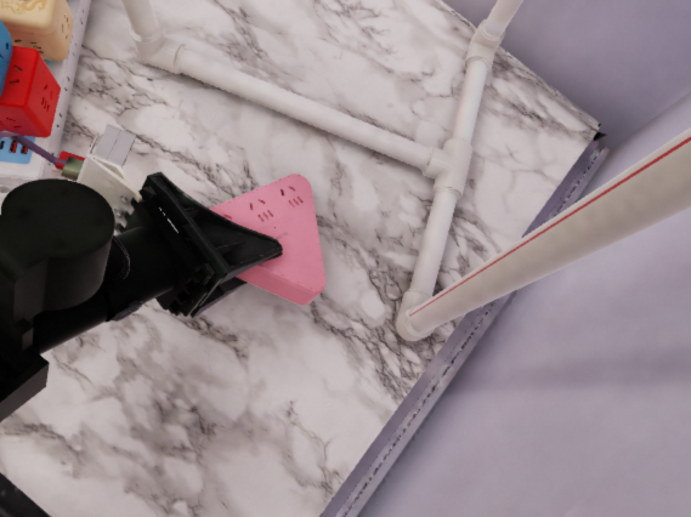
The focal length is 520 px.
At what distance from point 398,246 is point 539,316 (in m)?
0.17

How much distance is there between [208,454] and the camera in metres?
0.49

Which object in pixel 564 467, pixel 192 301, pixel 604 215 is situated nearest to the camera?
pixel 604 215

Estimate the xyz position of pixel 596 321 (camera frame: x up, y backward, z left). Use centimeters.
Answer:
(-4.8, -39.1, -19.2)

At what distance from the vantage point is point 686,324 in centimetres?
29.0

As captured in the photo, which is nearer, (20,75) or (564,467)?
(564,467)

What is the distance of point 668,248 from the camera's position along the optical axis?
37.1cm

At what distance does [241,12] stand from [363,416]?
19.13 inches

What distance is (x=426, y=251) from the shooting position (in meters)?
0.55

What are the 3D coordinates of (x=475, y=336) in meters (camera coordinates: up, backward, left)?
(-0.092, -0.612, -0.154)

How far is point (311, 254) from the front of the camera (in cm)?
49.5

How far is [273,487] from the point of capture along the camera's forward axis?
19.54 inches

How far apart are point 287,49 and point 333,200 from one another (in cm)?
19.8

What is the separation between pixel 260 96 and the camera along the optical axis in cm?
56.9

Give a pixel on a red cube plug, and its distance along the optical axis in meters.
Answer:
(27, 70), 0.464 meters

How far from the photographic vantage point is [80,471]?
1.551 ft

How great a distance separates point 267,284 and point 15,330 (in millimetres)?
208

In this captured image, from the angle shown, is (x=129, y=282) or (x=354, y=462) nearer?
(x=129, y=282)
